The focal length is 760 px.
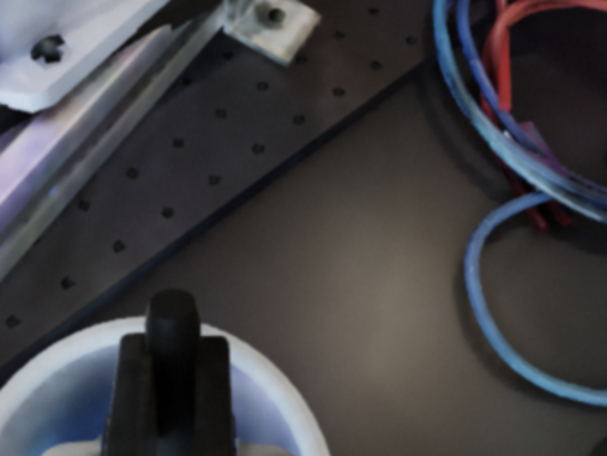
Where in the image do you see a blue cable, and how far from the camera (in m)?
[465, 31], 0.363 m

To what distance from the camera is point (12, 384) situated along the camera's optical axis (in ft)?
0.601

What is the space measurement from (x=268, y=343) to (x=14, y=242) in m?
0.108

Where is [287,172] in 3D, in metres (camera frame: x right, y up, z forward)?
(-0.008, 0.026, 0.347)

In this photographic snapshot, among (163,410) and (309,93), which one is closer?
(163,410)

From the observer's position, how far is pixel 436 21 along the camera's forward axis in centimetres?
36.3

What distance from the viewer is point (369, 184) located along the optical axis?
1.145 feet

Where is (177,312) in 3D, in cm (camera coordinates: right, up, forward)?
(-2.3, -1.6, 13.9)

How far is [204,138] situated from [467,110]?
0.118 m

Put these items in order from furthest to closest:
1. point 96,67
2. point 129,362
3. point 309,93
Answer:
point 309,93 > point 96,67 > point 129,362

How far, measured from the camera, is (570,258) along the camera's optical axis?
0.342m

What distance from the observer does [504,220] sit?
348 millimetres

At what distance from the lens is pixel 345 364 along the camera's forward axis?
12.13 inches

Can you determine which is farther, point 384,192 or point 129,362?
point 384,192

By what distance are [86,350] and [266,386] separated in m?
0.047

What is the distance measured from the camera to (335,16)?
38.0cm

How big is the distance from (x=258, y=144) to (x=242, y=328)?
0.083 metres

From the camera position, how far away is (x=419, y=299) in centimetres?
32.5
